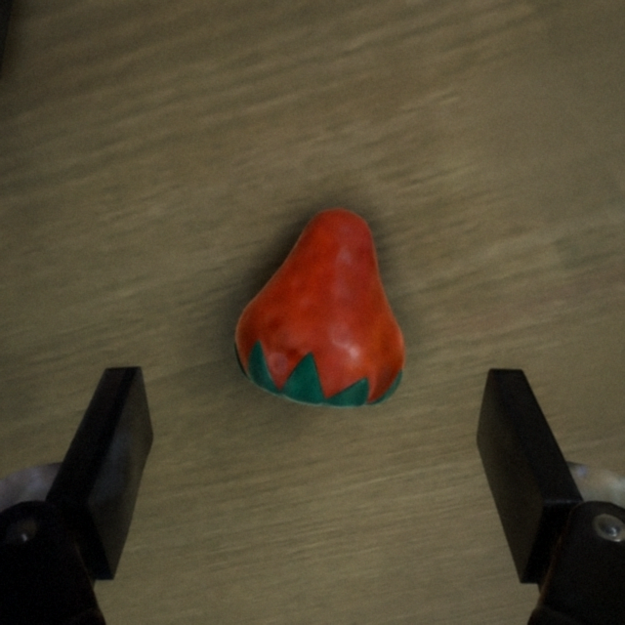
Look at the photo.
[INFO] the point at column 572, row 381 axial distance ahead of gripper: 4 cm
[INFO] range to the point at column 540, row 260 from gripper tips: 8 cm
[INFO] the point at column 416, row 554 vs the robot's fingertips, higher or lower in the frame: lower
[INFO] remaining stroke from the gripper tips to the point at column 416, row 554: 4 cm
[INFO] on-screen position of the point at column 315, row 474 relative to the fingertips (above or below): below
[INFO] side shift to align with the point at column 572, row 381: 8 cm to the right
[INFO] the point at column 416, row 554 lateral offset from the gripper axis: 4 cm to the right
